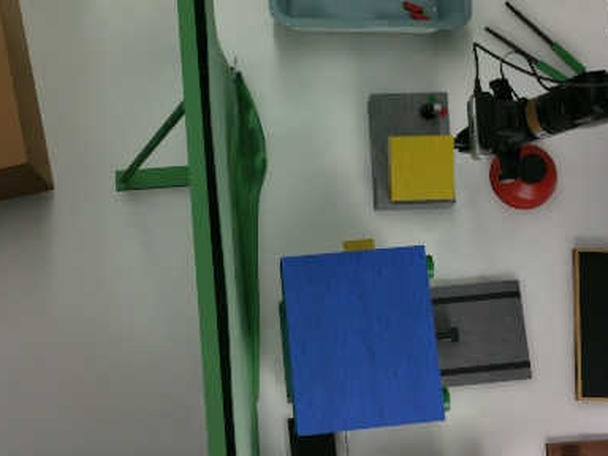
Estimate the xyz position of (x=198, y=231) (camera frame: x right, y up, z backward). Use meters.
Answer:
(-0.061, -0.002, -0.505)

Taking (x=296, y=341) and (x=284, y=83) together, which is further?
(x=284, y=83)

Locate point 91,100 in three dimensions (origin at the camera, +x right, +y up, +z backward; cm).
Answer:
(-32.8, 19.6, -134.1)

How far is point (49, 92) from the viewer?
133.9cm

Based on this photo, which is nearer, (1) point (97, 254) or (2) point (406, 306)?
(2) point (406, 306)

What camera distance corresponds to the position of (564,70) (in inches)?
54.92

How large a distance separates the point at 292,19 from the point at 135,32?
260mm

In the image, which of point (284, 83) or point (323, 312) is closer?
point (323, 312)

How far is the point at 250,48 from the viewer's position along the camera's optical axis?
1371 millimetres

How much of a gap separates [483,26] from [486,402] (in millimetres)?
597

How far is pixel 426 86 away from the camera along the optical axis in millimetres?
1377

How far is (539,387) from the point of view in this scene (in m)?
1.303

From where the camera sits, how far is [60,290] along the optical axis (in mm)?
1287

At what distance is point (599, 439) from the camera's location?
129.4 cm

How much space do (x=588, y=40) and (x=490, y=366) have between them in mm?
555

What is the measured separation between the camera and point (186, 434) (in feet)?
4.138

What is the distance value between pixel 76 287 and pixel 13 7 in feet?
1.406

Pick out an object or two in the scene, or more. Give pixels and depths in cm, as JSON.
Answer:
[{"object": "green cloth", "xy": [249, 121], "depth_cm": 134.2}, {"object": "machine", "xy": [336, 338], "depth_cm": 105.8}, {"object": "grey box station", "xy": [415, 121], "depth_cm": 132.1}]
